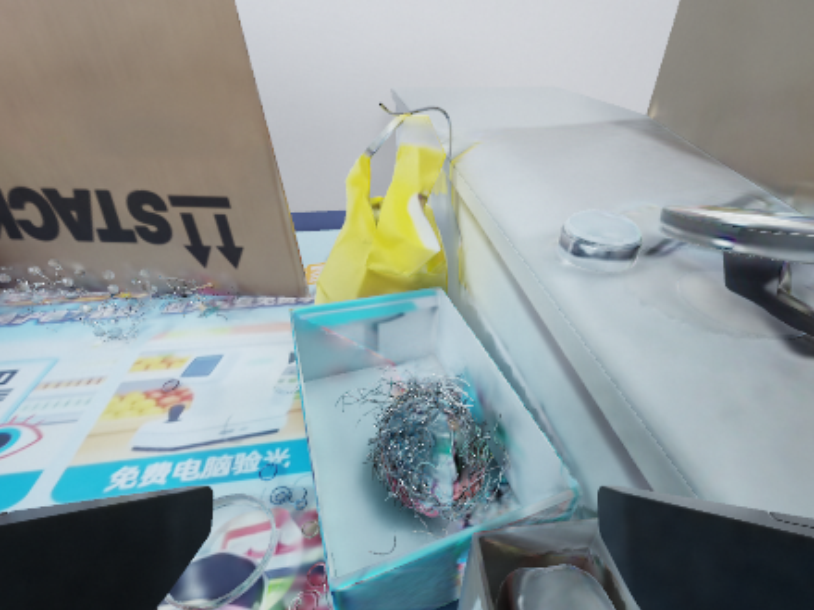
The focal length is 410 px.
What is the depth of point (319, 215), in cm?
89.9
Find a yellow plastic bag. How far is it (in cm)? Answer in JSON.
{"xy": [394, 257], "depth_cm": 46.3}
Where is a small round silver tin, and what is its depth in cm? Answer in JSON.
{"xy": [604, 235], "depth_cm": 29.1}
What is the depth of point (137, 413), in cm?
44.4
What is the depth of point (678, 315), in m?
0.260
